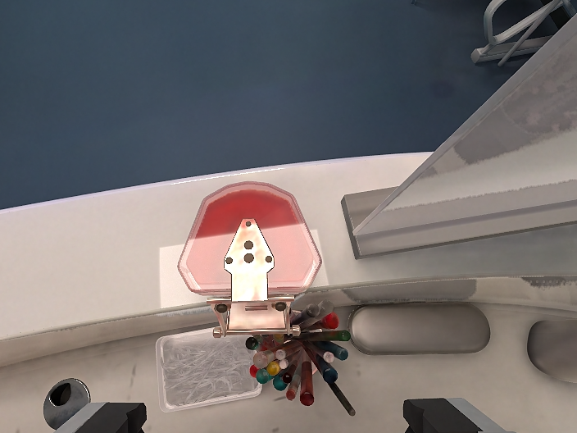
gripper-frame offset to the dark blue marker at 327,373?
1.9 inches right, 2.2 inches down, 6.8 inches forward.
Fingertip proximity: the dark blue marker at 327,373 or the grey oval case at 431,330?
The dark blue marker.
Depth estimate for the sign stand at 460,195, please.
Roughly 6.2 inches.
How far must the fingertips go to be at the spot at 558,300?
Roughly 16.4 inches.
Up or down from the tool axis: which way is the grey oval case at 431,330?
Down.
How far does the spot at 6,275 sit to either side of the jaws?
8.1 inches left.
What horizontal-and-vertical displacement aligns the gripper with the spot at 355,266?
2.5 inches right, 1.4 inches up.
